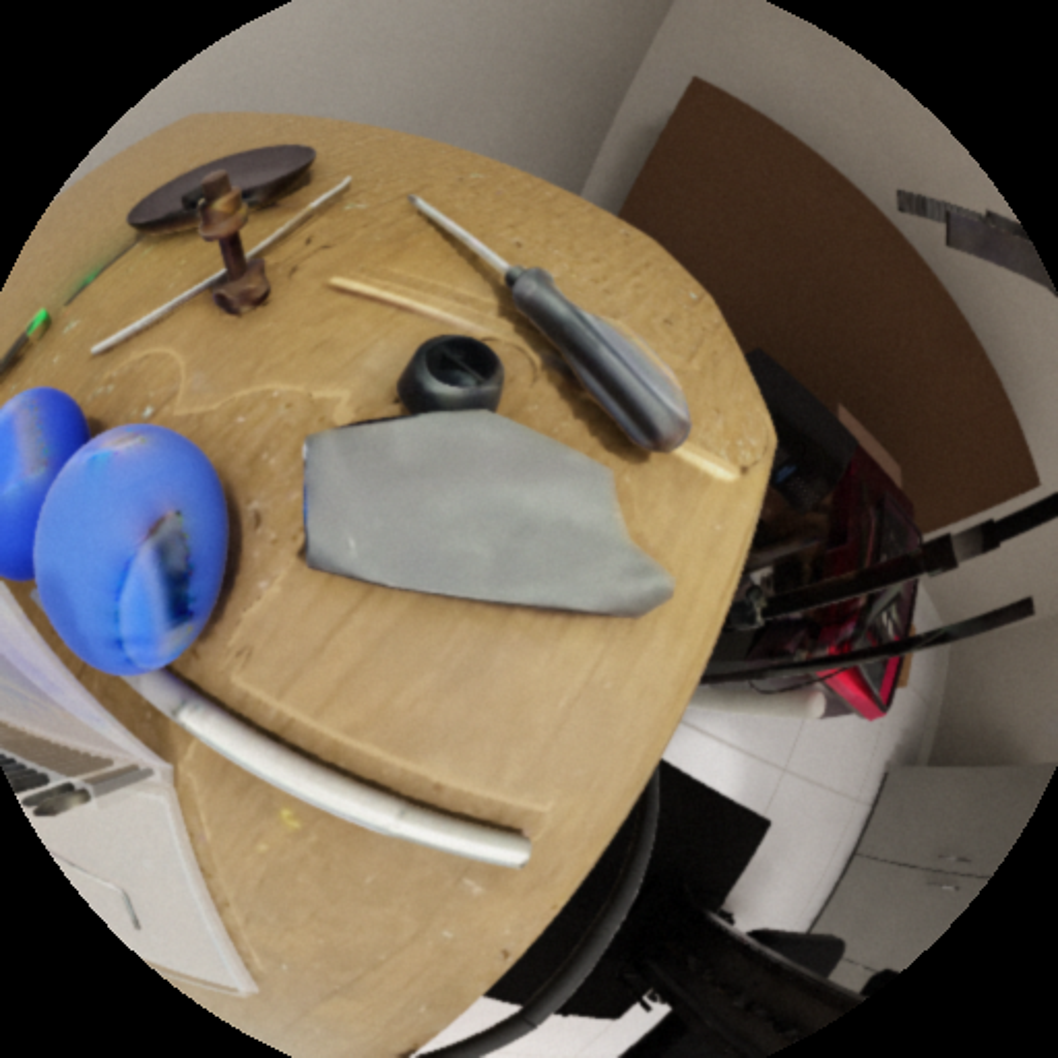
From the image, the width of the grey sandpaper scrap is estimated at 40mm.
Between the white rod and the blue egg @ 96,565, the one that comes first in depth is the blue egg.
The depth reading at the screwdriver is 84mm.
